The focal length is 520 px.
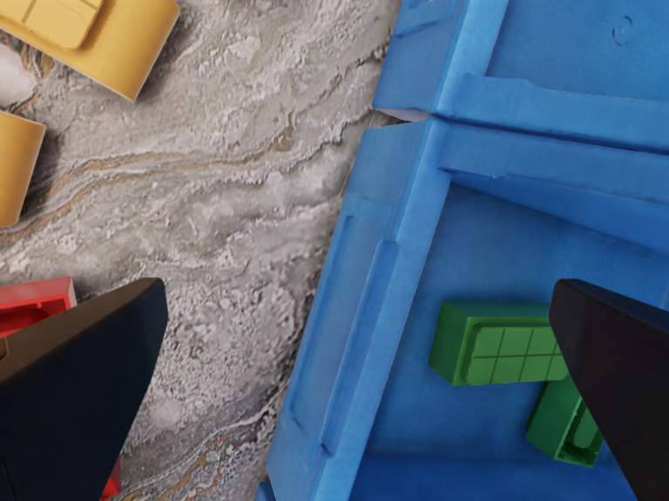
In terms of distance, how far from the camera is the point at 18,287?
0.160m

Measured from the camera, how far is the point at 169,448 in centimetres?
20.3

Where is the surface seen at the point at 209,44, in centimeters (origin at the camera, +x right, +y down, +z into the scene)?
(-4.2, -6.9, 17.4)

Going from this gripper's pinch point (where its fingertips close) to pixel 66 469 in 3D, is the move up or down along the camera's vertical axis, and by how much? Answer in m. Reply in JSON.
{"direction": "down", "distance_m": 0.020}

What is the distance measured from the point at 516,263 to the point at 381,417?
95mm

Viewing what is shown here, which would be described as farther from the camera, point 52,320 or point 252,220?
point 252,220

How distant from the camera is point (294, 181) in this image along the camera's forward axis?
198 mm

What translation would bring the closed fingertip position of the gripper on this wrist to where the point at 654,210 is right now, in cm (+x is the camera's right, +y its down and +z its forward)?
(7.4, -2.1, 1.8)

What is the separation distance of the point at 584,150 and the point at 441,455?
0.577 ft

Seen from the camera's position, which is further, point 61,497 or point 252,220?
point 252,220

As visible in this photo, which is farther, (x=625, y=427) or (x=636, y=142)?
(x=636, y=142)

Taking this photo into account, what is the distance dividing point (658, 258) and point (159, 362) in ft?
0.863

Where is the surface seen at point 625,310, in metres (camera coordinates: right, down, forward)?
(0.049, 0.010, 0.088)

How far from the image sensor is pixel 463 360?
0.219 metres

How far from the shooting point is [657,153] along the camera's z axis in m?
0.122

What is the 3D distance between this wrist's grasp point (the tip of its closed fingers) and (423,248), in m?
0.057

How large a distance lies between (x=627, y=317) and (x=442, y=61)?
9.8cm

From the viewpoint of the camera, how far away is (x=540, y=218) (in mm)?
245

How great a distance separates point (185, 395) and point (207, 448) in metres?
0.026

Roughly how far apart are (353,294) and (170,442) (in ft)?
0.315

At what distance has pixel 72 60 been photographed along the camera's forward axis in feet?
0.468

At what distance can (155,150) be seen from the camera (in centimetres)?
17.5

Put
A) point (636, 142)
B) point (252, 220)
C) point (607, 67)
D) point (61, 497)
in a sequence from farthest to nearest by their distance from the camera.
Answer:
1. point (607, 67)
2. point (252, 220)
3. point (636, 142)
4. point (61, 497)

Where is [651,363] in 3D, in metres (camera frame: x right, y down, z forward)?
(0.049, 0.018, 0.081)

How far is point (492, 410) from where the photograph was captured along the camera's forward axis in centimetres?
26.2

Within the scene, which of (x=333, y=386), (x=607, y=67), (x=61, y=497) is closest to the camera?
(x=61, y=497)

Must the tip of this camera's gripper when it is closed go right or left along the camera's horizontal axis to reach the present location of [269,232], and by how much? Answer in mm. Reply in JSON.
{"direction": "left", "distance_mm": 30}
